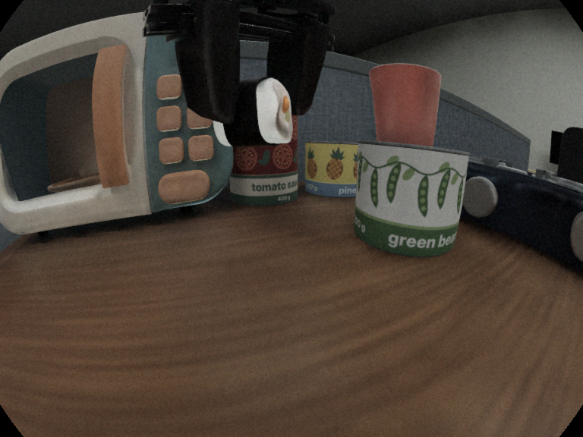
The distance from the camera to the pink tumbler at [411, 119] is 4.0 in.
The distance from the camera to the surface at [376, 191] comes out to 4.4 in.
The direct distance between the pink tumbler at [411, 119] and the surface at [376, 191] works out to 1.6 in.
The surface at [146, 294] and the surface at [311, 70] sit about 4.8 in from each other.
Of the two, the surface at [107, 121] and the surface at [496, 215], the one nearest the camera is the surface at [107, 121].
The z-distance from the camera to the surface at [401, 105] is 4.0 in.
Between the surface at [401, 105] and the surface at [87, 244], the distance is 8.0 in.
